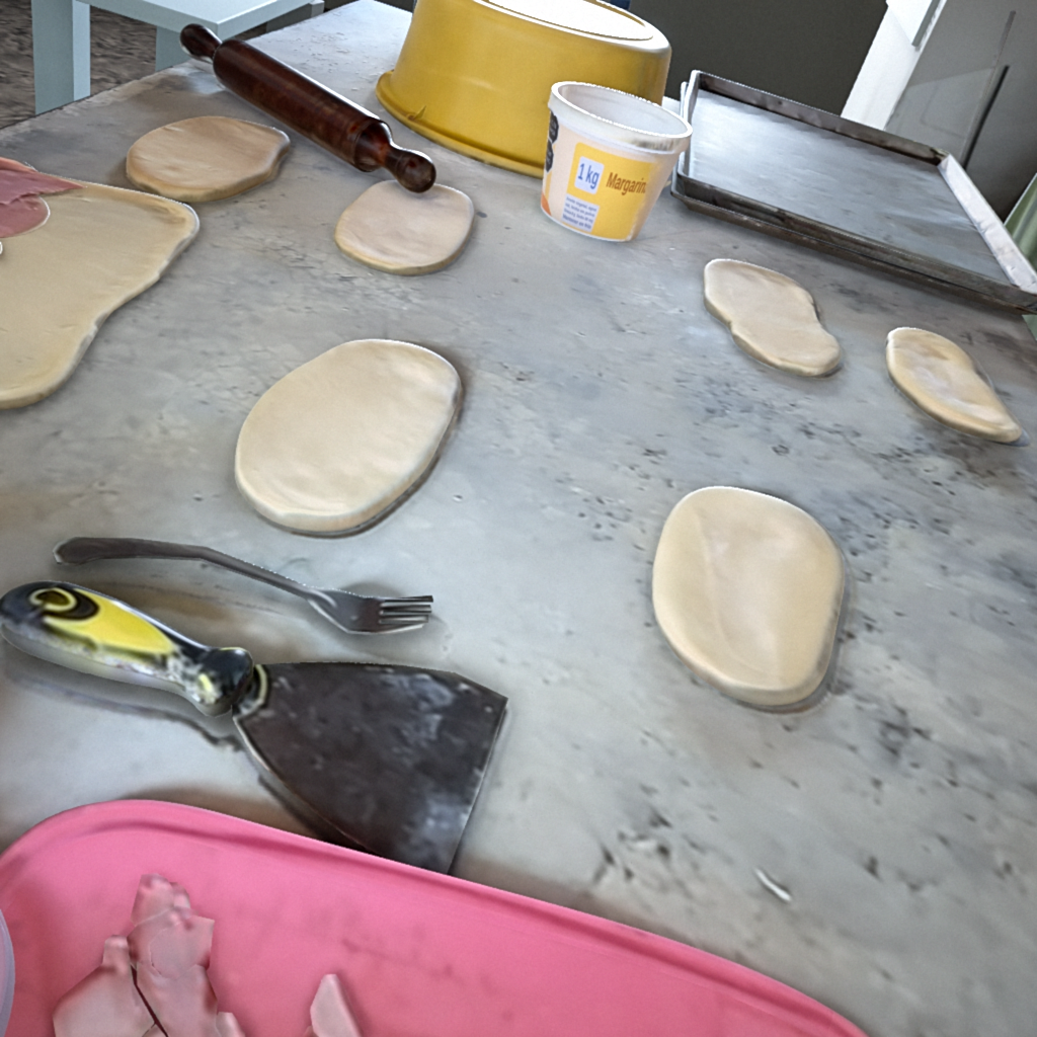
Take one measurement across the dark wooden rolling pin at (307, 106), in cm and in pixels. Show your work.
True span ~ 5.2 cm
Endpoints: (293, 130), (321, 85)
Span in the image = sqrt((321 - 293)**2 + (130 - 85)**2) = 53 px
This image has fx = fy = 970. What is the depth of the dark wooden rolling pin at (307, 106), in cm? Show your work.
Depth = focal length * true span / span in the image = 970 * 5.2 / 53 = 95.2 cm
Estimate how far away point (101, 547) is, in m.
0.455
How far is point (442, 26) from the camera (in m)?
1.056
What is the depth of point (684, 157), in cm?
115.1
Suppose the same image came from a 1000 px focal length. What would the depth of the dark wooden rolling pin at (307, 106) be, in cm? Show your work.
Depth = focal length * true span / span in the image = 1000 * 5.2 / 53 = 98.1 cm
